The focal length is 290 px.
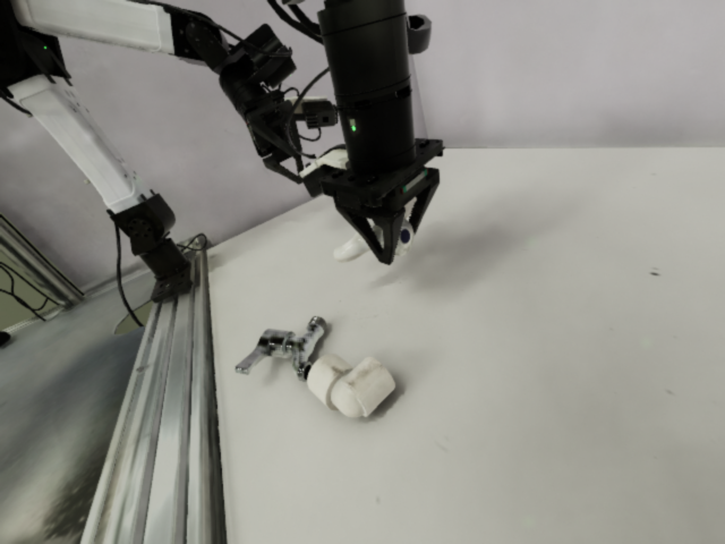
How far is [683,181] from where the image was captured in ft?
1.165

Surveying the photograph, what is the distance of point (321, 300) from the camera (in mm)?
389

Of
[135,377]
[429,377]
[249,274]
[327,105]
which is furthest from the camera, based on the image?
[249,274]

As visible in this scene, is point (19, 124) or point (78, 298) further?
point (78, 298)

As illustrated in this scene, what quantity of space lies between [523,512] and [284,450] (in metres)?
0.166

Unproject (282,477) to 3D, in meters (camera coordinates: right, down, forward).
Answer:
(-0.059, 0.151, 0.214)

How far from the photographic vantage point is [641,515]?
14.4cm

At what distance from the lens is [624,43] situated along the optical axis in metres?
0.464

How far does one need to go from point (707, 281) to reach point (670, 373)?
0.354 ft

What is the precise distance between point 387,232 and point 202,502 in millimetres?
243

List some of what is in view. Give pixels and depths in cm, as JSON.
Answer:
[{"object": "white plastic pipe fitting", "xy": [334, 381], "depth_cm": 22.8}, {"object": "silver chrome water faucet", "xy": [274, 338], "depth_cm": 30.5}]

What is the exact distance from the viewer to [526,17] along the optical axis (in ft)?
1.837

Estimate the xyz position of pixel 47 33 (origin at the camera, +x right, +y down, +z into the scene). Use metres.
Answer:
(-0.439, -0.332, 0.405)

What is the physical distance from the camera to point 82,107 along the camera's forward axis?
0.449m

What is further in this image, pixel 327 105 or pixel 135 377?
pixel 327 105

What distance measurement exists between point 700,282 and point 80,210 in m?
0.985

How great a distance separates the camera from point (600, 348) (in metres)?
0.219

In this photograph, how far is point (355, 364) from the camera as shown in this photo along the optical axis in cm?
28.1
